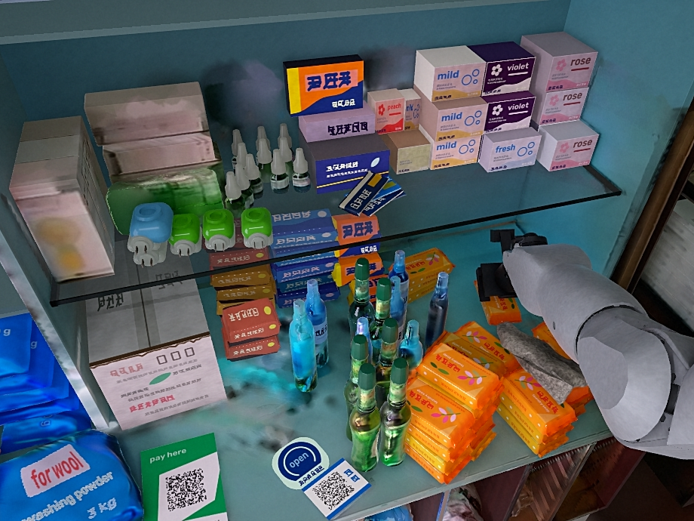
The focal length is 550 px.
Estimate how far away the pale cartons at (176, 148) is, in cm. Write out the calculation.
Real size ≈ 17.7 cm
Endpoints: (103, 156), (217, 144)
Size in pixels = √((217 - 103)² + (156 - 144)²) = 115 px
Depth = focal length × real size / size in pixels = 550 × 17.7 / 115 = 84.7 cm
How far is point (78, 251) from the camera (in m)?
0.77
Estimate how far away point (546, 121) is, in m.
1.07
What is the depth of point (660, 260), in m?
1.19
